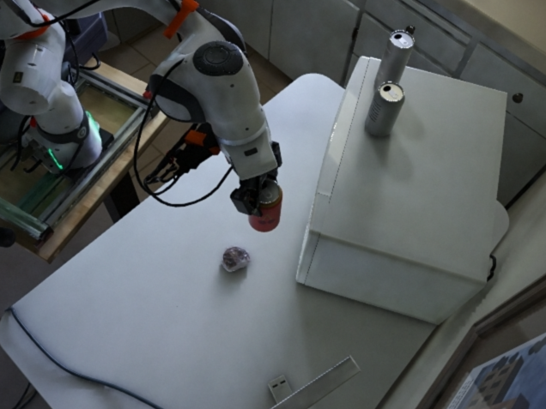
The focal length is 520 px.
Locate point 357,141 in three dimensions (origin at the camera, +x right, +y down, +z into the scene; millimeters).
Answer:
(193, -145, 1176)

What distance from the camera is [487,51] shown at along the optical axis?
162.9 cm

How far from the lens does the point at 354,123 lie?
1.199 metres

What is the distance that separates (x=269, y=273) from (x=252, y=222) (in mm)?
336

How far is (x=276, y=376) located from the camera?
1.215 m

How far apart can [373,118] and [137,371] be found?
789 millimetres

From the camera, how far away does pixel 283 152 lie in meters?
1.521

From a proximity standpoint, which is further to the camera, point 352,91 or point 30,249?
point 30,249

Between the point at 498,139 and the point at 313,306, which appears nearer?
the point at 498,139

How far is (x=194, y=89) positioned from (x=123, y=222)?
726 millimetres

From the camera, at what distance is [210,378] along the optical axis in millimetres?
1205

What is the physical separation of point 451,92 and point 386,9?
2.297 ft

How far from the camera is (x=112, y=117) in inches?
60.76

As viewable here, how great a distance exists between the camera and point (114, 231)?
1.369 metres

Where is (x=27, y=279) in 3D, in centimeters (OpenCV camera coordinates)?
(-97.0, 29.6, 206.5)

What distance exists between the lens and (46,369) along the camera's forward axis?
47.02 inches

